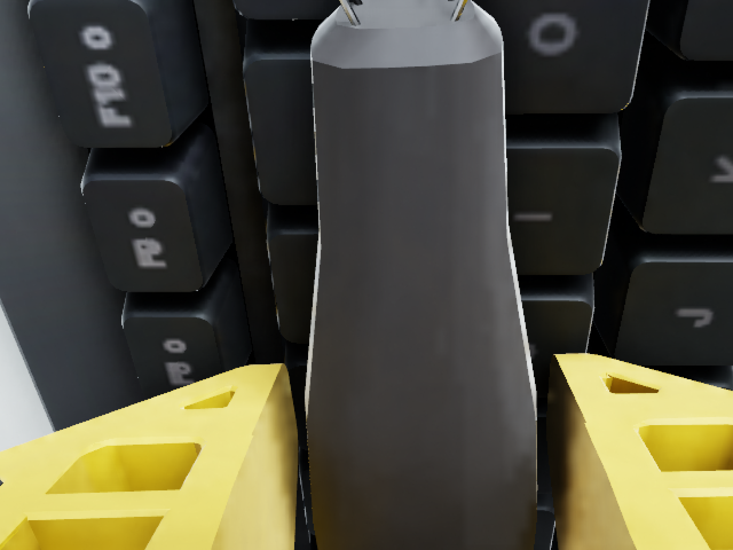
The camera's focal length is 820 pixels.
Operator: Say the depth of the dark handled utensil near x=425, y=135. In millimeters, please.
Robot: I'd say 59 millimeters.
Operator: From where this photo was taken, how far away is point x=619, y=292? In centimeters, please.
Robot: It's roughly 9.1 centimeters from the lens.
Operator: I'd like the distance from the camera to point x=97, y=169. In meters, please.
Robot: Roughly 0.082 meters from the viewpoint.
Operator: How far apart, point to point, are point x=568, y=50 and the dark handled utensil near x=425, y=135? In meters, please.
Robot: The distance is about 0.020 meters.
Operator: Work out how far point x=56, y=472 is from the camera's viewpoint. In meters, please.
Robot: Roughly 0.069 meters from the viewpoint.
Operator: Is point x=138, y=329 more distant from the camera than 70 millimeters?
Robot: Yep.
